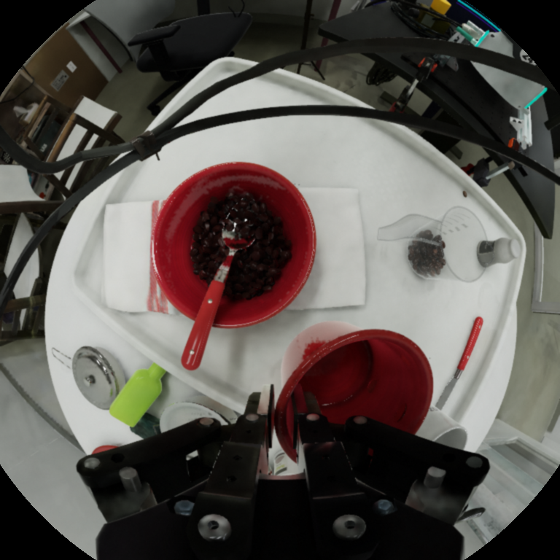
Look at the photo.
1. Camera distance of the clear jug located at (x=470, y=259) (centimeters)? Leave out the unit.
21.2
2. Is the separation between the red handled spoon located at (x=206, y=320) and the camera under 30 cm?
Yep.
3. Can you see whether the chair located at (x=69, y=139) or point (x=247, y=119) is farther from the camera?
chair located at (x=69, y=139)
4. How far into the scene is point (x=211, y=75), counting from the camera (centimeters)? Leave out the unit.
26.3
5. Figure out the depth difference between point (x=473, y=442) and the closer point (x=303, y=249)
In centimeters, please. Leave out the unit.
4.3
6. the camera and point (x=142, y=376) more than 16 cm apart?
Yep.
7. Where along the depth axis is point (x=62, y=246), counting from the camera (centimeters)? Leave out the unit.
27.2
